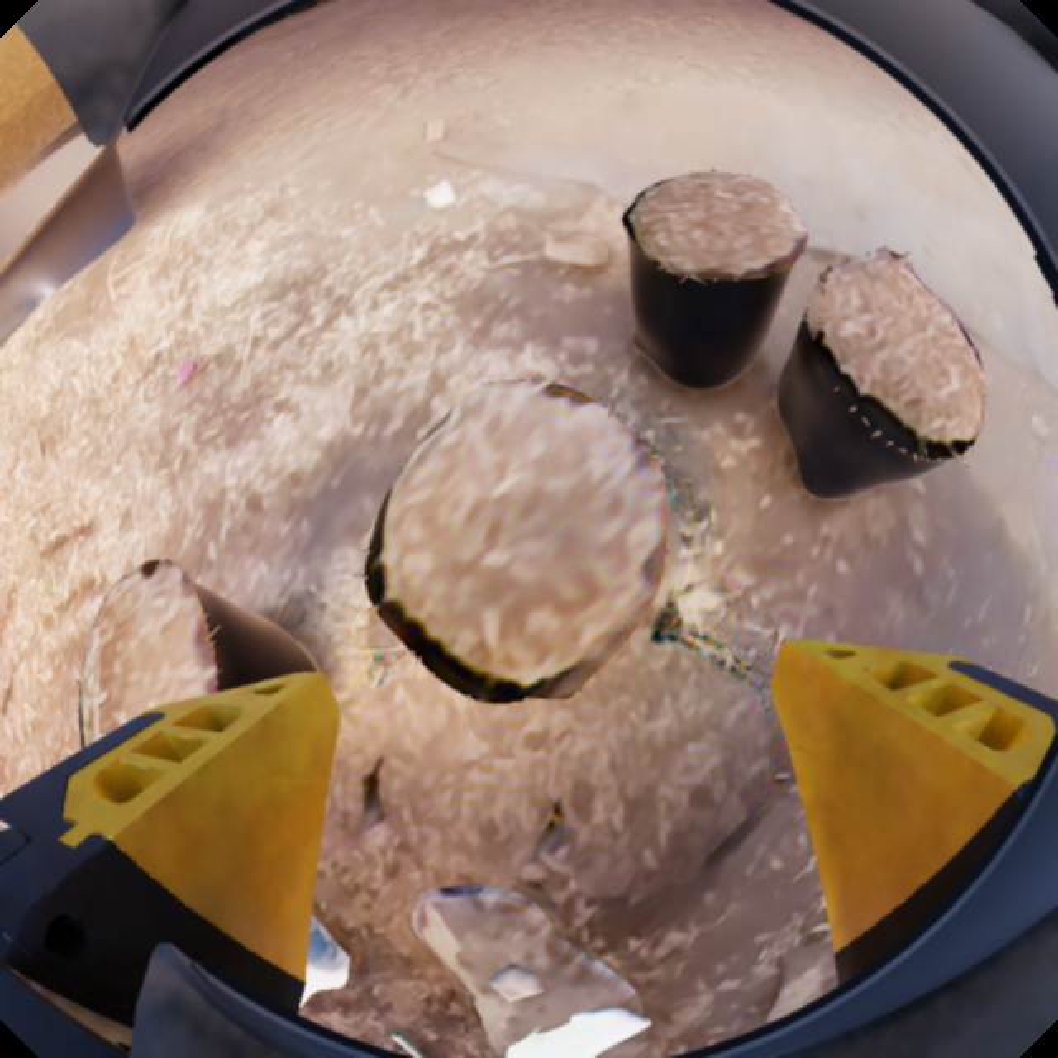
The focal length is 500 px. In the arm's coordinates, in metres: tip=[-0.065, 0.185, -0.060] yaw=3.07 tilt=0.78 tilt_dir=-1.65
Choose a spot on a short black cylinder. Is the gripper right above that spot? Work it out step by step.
Short black cylinder: pixel (528, 546)
Spot straight below the gripper: (551, 685)
Offset right in the picture ≈ -0.004 m
Offset up in the picture ≈ 0.040 m
Picture right, in the arm's axes = (cos(yaw), sin(yaw)) = (cos(3.07), sin(3.07)) = (-0.997, 0.072)
Picture up, in the arm's axes = (-sin(yaw), cos(yaw)) = (-0.072, -0.997)
Move = offset right · picture right + offset up · picture up = -0.004 · (-0.997, 0.072) + 0.040 · (-0.072, -0.997) = (0.001, -0.040) m
Goal = tip + move = (-0.065, 0.185) + (0.001, -0.040) = (-0.064, 0.145) m
Distance to move = √(0.001² + (-0.040)²) = 0.040 m
Lined up (within 0.02 m)? 0.040 ≥ 0.02, so no
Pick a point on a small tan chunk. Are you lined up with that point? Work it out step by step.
Small tan chunk: pixel (594, 252)
Spot straight below the gripper: (551, 685)
Offset right in the picture ≈ 0.052 m
Offset up in the picture ≈ 0.281 m
Picture right, in the arm's axes = (cos(yaw), sin(yaw)) = (cos(3.07), sin(3.07)) = (-0.997, 0.072)
Picture up, in the arm's axes = (-sin(yaw), cos(yaw)) = (-0.072, -0.997)
Move = offset right · picture right + offset up · picture up = 0.052 · (-0.997, 0.072) + 0.281 · (-0.072, -0.997) = (-0.072, -0.276) m
Goal = tip + move = (-0.065, 0.185) + (-0.072, -0.276) = (-0.137, -0.091) m
Distance to move = √((-0.072)² + (-0.276)²) = 0.285 m
Lined up (within 0.02 m)? 0.285 ≥ 0.02, so no
